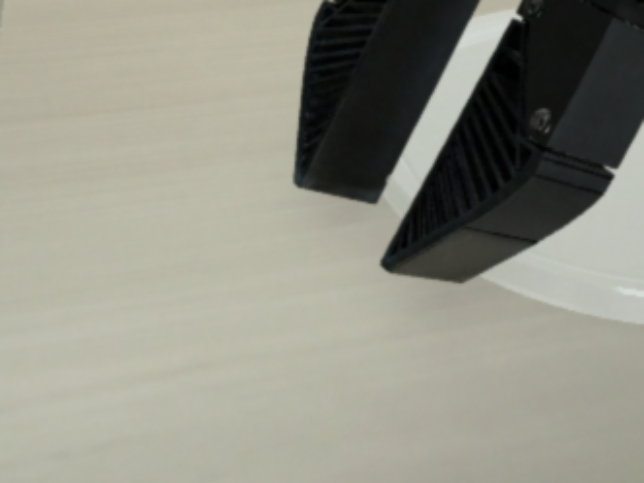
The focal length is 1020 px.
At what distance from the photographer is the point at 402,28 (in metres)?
0.24

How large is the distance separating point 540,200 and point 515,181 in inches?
0.39

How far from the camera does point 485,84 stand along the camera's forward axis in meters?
0.21

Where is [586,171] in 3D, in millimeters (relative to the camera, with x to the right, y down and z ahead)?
(55, -14, 209)

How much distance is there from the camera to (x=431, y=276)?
23.5 centimetres

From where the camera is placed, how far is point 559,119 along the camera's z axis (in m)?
0.20

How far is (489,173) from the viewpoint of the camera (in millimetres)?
211

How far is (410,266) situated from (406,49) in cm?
5.6

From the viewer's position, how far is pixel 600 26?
19.1cm

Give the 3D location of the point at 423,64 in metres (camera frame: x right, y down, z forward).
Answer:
(0.026, -0.044, 0.251)

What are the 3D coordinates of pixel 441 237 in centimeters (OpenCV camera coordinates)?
(2.5, -0.1, 21.6)

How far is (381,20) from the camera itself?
238 mm

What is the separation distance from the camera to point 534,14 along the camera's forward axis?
203mm

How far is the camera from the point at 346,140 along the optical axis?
25.1 centimetres
